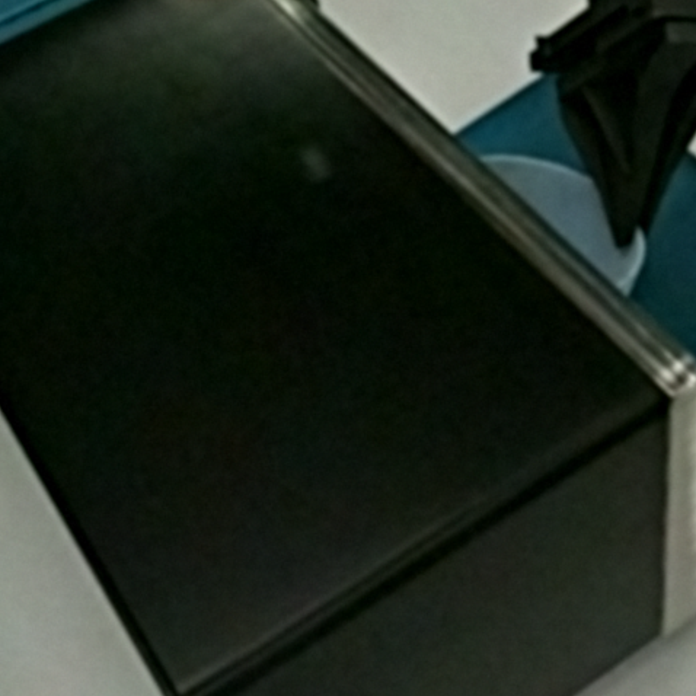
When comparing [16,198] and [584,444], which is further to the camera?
[16,198]

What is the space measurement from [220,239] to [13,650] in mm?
263

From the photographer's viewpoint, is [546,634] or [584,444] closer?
[584,444]

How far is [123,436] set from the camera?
1.793 feet

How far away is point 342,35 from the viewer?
668 mm

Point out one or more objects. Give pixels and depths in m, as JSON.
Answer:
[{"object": "black toaster oven", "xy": [404, 498], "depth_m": 0.511}]

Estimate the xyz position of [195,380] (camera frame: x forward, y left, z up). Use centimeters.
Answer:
(55.7, 5.8, -1.2)

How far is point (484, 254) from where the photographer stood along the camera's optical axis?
0.574 metres

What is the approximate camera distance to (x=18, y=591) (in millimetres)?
757

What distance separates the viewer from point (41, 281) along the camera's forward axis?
0.601 metres

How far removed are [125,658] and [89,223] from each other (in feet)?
0.757

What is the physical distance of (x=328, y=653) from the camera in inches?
19.75

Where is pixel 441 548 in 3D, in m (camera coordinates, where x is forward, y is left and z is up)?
(0.501, -0.032, -0.068)

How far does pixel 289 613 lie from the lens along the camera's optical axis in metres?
0.491

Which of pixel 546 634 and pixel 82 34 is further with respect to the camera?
pixel 82 34

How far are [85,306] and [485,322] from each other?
0.164 metres

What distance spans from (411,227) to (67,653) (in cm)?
29.5

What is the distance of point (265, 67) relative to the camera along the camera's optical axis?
2.176ft
